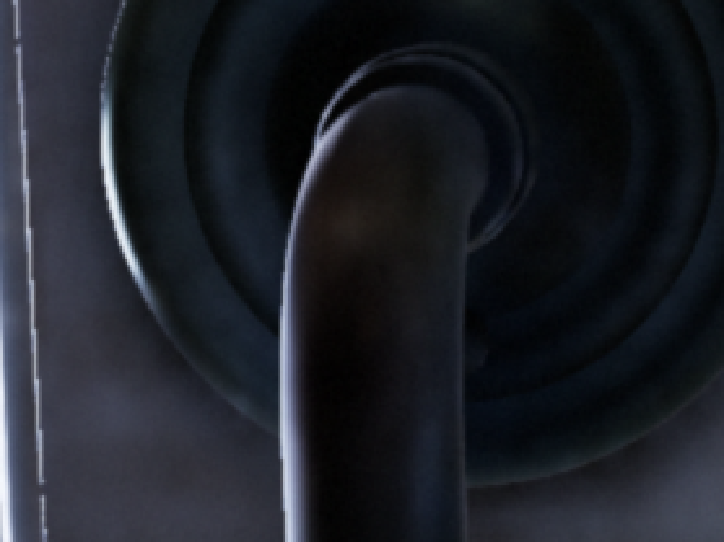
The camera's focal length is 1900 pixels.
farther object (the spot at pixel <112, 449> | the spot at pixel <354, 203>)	the spot at pixel <112, 449>
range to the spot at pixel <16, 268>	199 millimetres
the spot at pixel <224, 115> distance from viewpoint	181 millimetres
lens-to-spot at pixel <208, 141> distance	181 millimetres
